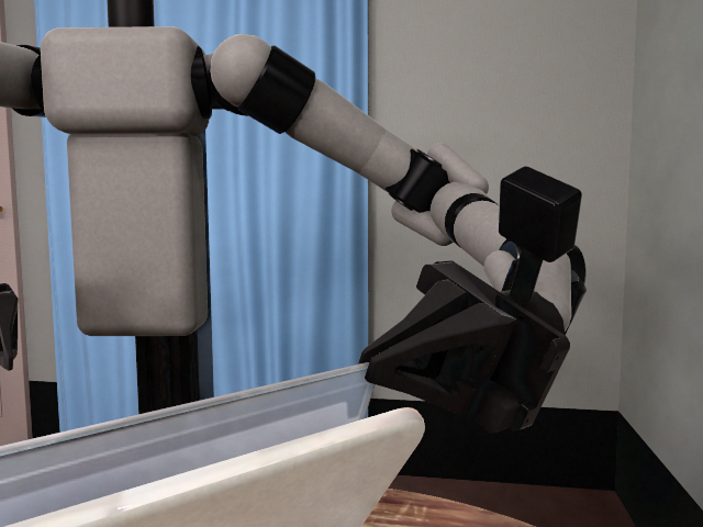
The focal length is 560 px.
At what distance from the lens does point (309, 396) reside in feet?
0.92

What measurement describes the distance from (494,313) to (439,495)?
1.85 metres

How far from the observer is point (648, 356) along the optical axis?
1695 mm

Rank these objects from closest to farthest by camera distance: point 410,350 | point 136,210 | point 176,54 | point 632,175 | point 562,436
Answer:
point 410,350 < point 176,54 < point 136,210 < point 632,175 < point 562,436

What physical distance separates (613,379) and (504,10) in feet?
4.35

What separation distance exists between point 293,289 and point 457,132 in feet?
2.68

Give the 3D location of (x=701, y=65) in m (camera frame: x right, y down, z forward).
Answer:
(0.852, -0.483, 1.369)

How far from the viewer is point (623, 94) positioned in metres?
1.87

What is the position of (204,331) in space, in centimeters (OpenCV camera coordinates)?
(-25.0, 11.5, 95.4)

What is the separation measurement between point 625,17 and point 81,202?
181.9 cm

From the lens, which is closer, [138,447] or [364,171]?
[138,447]

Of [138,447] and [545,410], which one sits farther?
[545,410]

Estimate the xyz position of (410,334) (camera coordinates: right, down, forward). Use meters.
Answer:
(0.033, 0.040, 0.314)

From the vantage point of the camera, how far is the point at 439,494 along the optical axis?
1.99 m

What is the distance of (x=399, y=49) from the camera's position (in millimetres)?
1971

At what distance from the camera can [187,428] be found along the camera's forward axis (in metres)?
0.24

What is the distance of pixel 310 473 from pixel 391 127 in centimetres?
185.5

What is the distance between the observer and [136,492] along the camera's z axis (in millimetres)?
196

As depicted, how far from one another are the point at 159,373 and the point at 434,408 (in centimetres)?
137.2

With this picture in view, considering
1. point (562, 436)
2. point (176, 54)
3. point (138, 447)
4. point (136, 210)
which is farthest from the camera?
point (562, 436)

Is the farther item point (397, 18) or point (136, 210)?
point (397, 18)

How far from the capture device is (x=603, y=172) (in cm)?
190.3

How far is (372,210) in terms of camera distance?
80.45 inches
